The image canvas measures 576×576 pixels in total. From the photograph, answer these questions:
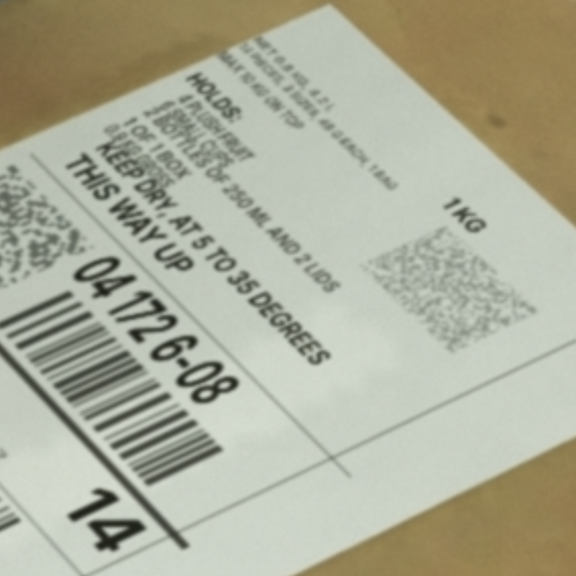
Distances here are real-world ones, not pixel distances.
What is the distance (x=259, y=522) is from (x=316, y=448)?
0.016 metres

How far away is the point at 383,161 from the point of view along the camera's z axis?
760mm

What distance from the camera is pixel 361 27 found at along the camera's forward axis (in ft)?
2.574

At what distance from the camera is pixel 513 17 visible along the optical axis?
30.85 inches

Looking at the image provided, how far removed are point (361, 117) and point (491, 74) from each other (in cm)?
2.1

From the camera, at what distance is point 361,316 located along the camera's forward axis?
73.5 centimetres

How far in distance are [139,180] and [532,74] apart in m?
0.060

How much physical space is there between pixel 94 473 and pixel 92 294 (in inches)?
1.46

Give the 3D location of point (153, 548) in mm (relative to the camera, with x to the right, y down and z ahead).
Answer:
(-18, 34, 703)

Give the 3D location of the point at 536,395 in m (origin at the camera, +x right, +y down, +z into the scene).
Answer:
(0.034, 0.015, 0.720)

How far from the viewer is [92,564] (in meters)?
0.701

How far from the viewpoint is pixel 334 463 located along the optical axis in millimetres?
713

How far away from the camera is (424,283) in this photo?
0.739m

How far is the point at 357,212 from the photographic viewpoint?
752mm

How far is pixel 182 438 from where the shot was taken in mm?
719

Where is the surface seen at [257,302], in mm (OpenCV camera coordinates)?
(-4, 2, 739)
